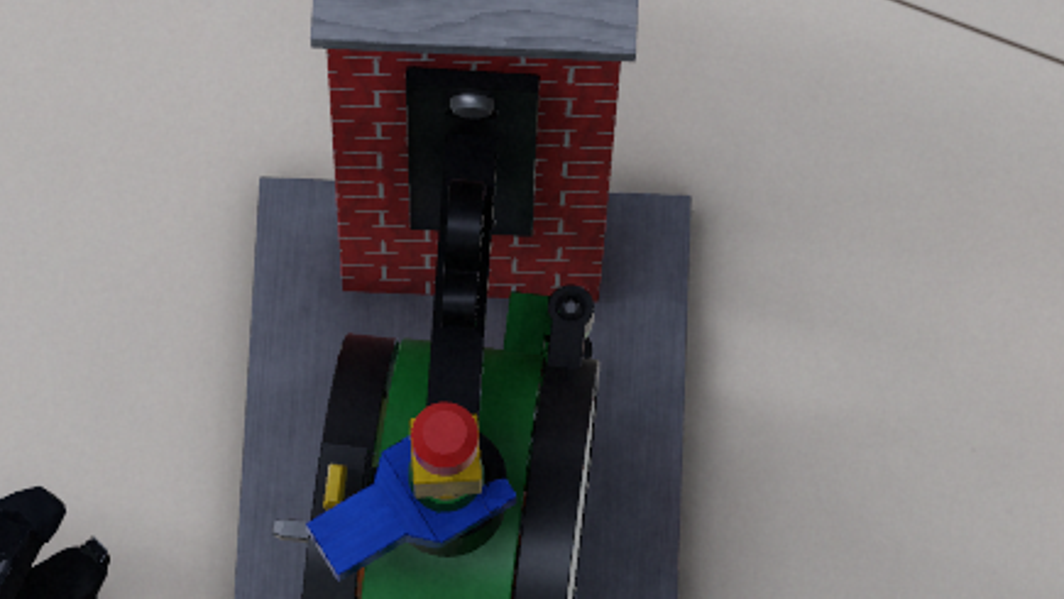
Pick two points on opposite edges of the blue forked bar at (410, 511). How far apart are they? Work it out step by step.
Real size ~ 2.3 cm
Endpoints: (380, 457), (431, 547)
Size in the image = sqrt((431 - 380)**2 + (547 - 457)**2) = 103 px
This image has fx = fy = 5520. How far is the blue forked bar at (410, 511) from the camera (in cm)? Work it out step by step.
Distance = focal length * real size / size in the image = 5520 * 2.3 / 103 = 123.3 cm
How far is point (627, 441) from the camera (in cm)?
141.1
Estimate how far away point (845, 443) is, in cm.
142.5
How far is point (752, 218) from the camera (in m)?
1.443
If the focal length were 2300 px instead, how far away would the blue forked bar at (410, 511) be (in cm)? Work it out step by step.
Distance = focal length * real size / size in the image = 2300 * 2.3 / 103 = 51.4 cm
